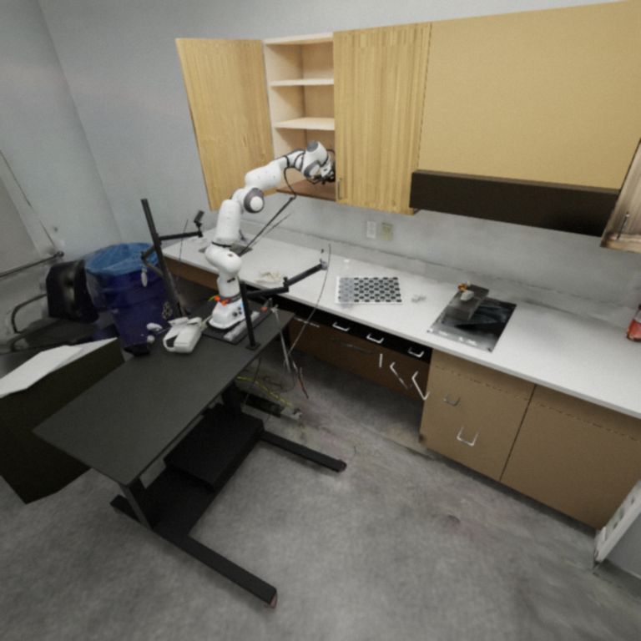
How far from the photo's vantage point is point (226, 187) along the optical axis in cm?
207.0

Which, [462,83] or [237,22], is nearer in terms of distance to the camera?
[462,83]

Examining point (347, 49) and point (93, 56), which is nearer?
point (347, 49)

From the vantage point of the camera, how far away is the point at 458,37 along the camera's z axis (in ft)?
4.671

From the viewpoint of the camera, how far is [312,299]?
2.210 m

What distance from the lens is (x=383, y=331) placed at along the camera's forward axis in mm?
1996

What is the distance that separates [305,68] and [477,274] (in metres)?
1.555

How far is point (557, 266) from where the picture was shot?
1918 mm

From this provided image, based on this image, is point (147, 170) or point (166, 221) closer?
point (147, 170)

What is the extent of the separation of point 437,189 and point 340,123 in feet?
1.993

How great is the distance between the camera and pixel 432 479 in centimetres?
216.4

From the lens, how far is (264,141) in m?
2.127

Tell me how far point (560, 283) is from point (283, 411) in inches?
71.42

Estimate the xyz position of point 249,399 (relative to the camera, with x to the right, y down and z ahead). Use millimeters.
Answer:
(-503, 563, 2690)

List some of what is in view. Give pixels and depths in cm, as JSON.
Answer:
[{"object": "headset", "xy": [184, 343], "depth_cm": 188.7}, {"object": "wooden cabinet door", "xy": [232, 113], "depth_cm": 193.8}, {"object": "white panel", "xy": [33, 370], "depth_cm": 195.5}, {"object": "office chair", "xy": [75, 270], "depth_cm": 268.6}, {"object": "checkerboard calibration board", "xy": [381, 290], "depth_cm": 223.6}]

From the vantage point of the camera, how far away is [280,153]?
224.7 cm

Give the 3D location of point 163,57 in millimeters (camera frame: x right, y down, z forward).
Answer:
(-1101, -1843, 2638)

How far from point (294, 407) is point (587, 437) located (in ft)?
5.575
